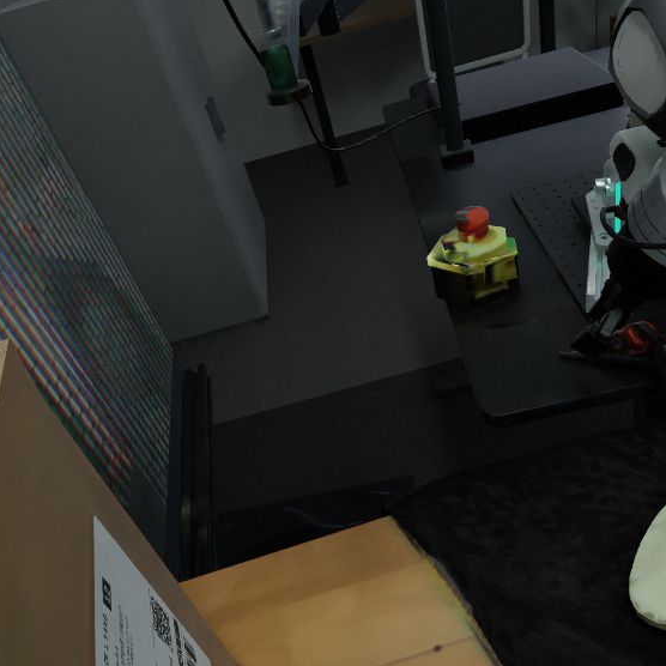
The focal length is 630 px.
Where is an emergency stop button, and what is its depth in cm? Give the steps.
Position in the image: (462, 276)
Edges: (464, 207), (480, 306)
Size in pixels = √((480 − 464)² + (306 − 207)²) = 100 px
True size ≈ 12.7 cm
Distance = focal length × true size ÷ size in pixels = 630 × 12.7 ÷ 100 = 80.0 cm
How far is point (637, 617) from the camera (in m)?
0.448
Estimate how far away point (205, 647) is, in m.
0.415
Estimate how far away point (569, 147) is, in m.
1.155
